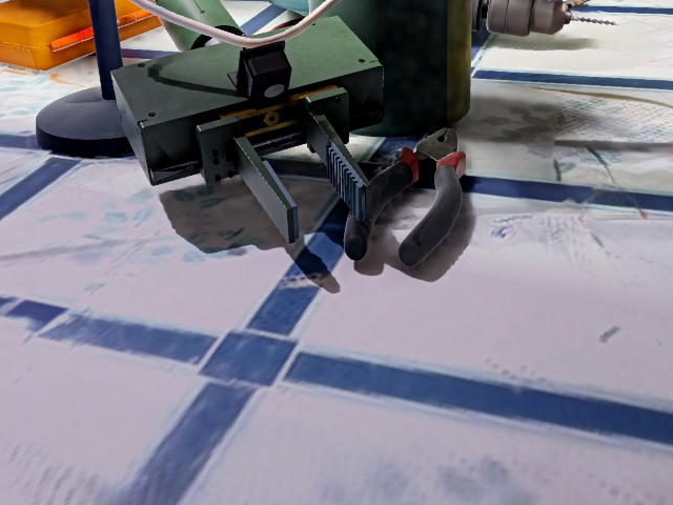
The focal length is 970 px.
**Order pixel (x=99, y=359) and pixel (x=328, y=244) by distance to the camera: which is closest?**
Pixel (x=99, y=359)

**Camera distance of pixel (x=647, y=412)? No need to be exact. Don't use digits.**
Forty-one centimetres

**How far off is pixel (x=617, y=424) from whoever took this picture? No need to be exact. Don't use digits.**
Forty-one centimetres

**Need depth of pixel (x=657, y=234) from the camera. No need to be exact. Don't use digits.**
Fifty-five centimetres

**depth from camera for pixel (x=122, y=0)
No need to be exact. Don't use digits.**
Ninety-two centimetres

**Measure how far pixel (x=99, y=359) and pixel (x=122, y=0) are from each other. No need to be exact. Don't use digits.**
Fifty-four centimetres

